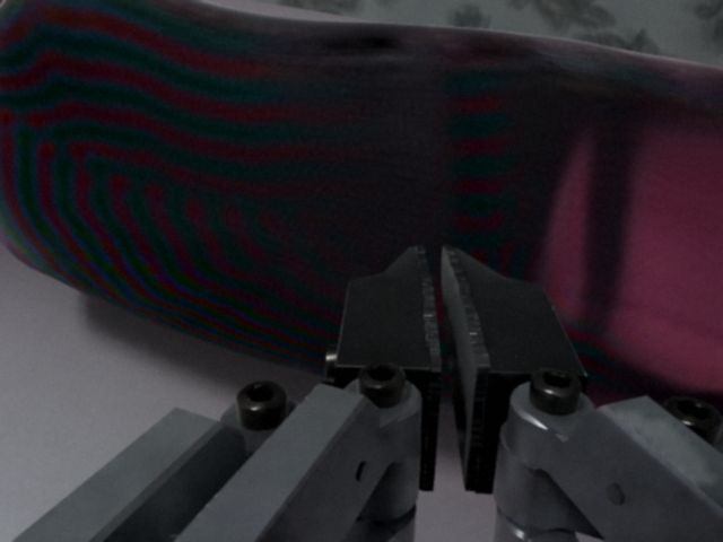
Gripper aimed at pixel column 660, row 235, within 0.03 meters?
No.
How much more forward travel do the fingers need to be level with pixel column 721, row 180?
Approx. 0.072 meters.
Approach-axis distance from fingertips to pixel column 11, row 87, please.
Approx. 0.113 meters.
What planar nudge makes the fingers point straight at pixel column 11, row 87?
0.163 meters left, then 0.022 meters up.
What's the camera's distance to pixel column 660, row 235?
Approx. 0.196 meters.
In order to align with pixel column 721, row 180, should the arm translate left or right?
Right.
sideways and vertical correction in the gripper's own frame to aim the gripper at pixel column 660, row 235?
0.080 meters right, then 0.018 meters down.
